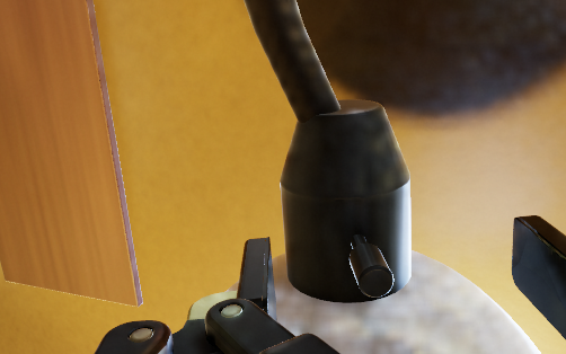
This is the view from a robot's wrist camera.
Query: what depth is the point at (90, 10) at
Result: 0.491 m from the camera.
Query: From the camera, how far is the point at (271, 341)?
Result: That's 0.104 m.
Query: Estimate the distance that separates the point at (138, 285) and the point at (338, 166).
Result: Estimated: 0.469 m.
